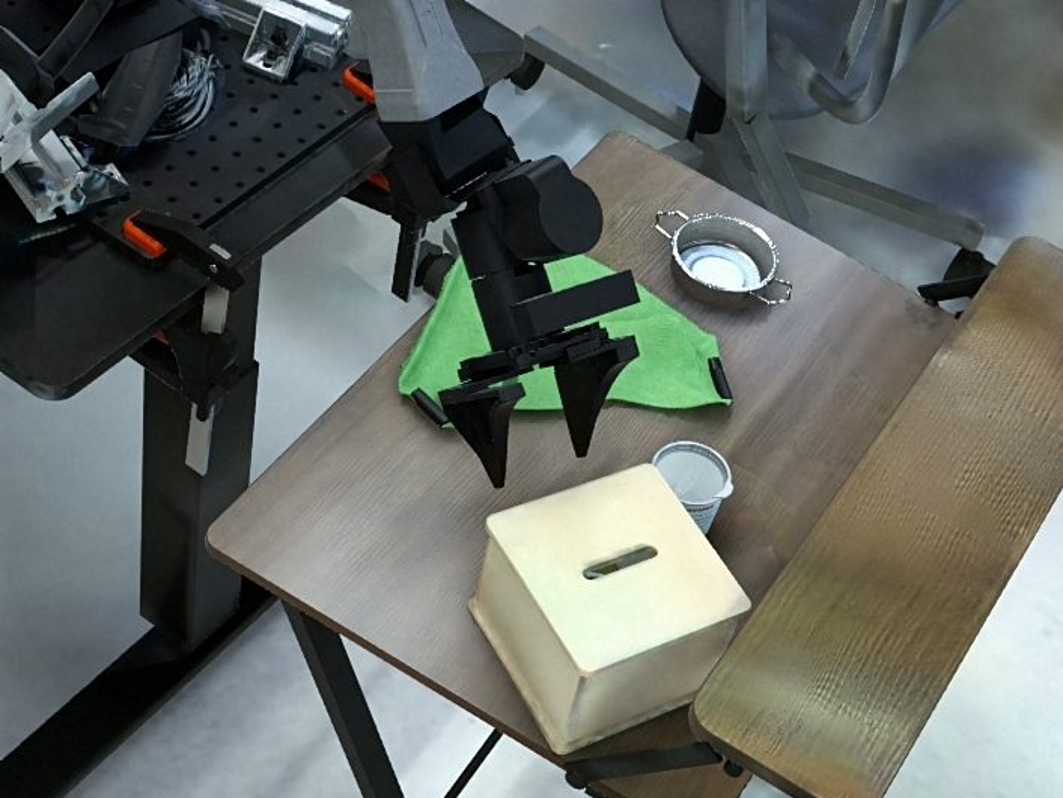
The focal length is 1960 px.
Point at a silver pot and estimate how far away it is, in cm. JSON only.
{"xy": [724, 279], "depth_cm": 178.8}
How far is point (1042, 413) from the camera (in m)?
1.597
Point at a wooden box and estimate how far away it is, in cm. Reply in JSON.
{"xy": [658, 654], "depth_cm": 140.2}
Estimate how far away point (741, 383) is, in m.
1.713
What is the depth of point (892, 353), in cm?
178.4
